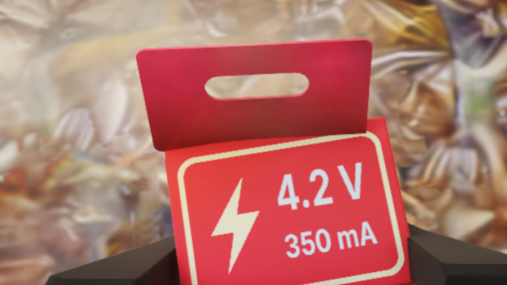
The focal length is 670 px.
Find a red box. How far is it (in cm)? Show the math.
Pixel: (237, 219)
Edge pixels: (168, 188), (390, 145)
Apparent size = √((390 − 168)² + (188 − 145)²) = 226 px
Real size ≈ 5.5 cm
Distance = focal length × real size ÷ apparent size = 670 × 5.5 ÷ 226 = 16.3 cm
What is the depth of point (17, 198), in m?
0.266
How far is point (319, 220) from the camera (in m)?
0.160
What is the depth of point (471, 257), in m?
0.136
